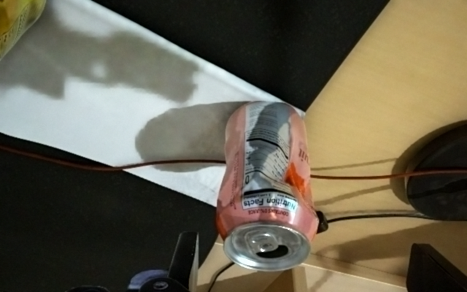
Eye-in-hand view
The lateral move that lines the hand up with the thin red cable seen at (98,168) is 15.3 centimetres left.
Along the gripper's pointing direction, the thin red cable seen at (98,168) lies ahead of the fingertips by 18.2 centimetres.
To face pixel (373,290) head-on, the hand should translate 15.8 centimetres right and 20.8 centimetres down.
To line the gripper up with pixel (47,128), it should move 18.6 centimetres left and 2.8 centimetres up.
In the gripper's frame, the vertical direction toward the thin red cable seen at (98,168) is down.
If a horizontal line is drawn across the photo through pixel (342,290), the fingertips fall above it.
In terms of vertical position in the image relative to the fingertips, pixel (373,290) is further down.
